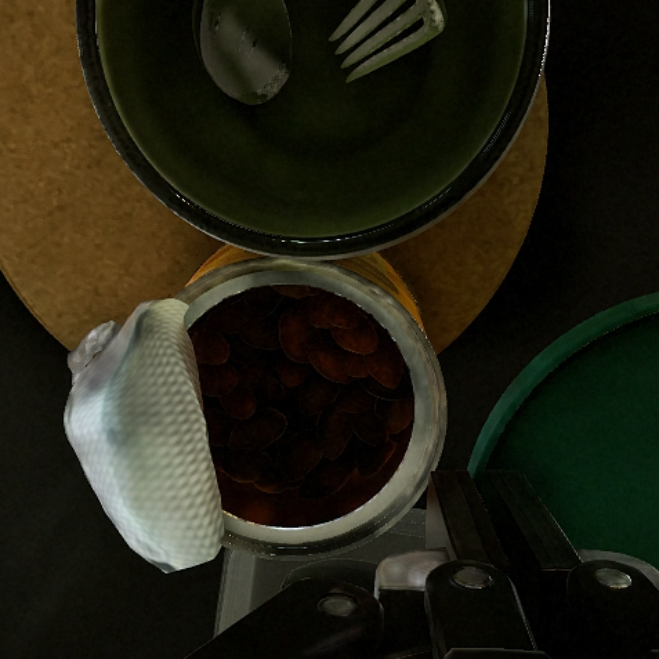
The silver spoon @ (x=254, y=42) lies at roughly 26.0 cm from the camera.
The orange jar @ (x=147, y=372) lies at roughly 23.2 cm from the camera.
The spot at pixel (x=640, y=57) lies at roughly 28.3 cm from the camera.
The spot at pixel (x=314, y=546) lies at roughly 25.4 cm from the camera.
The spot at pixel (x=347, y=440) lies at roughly 27.5 cm from the camera.
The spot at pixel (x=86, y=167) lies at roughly 28.7 cm from the camera.
